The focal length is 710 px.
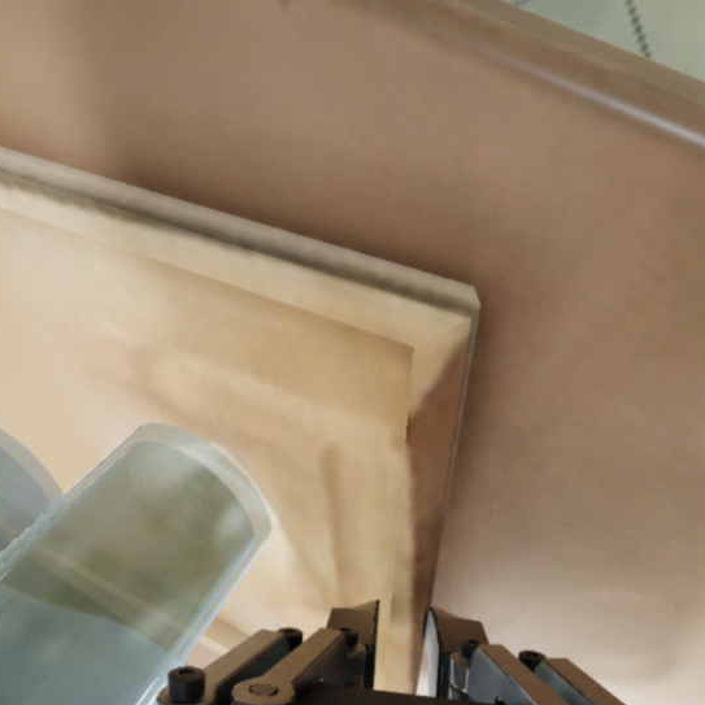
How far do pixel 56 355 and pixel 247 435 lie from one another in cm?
8.0

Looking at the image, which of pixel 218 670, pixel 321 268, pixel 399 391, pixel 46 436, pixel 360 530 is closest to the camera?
pixel 218 670

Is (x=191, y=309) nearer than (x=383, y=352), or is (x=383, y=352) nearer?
(x=383, y=352)

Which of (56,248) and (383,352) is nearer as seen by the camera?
(383,352)

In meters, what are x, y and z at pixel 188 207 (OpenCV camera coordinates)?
(-0.040, -0.036, 0.175)

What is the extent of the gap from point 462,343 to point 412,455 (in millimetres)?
38

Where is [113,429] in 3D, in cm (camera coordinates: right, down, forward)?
(-8.7, 2.8, 25.3)

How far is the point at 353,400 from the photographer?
18.0 cm

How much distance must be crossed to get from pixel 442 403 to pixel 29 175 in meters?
0.118

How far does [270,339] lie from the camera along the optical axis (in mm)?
182

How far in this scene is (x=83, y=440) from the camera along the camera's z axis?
27.1 centimetres

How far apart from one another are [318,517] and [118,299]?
0.090 metres

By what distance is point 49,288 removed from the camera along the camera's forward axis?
0.219 metres

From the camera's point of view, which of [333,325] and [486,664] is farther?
[333,325]

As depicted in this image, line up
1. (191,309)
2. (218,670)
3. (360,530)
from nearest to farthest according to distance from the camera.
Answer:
(218,670) → (191,309) → (360,530)

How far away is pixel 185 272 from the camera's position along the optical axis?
18.3 cm

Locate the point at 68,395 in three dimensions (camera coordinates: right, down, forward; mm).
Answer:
(-104, 16, 255)

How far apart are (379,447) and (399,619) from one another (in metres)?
0.066

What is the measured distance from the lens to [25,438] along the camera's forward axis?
0.979ft

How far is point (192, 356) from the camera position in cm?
20.3

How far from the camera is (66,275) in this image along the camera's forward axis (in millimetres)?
210

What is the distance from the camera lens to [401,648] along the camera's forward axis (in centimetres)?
22.6

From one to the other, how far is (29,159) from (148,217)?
0.186 ft
